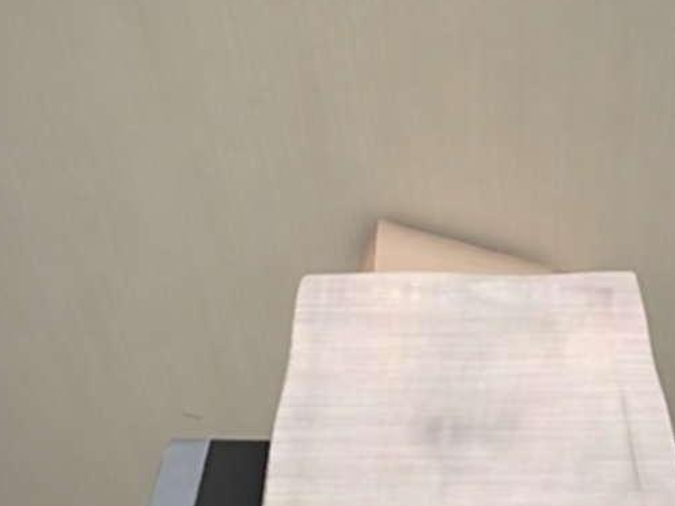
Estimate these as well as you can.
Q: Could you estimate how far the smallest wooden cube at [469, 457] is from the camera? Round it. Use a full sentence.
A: The smallest wooden cube at [469, 457] has a depth from the camera of 9 centimeters.
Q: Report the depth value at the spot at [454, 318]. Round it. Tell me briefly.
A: The depth of the spot at [454, 318] is 11 centimeters.
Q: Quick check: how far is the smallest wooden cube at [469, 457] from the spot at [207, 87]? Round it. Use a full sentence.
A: The estimated distance from the spot at [207, 87] to the smallest wooden cube at [469, 457] is 23 centimeters.
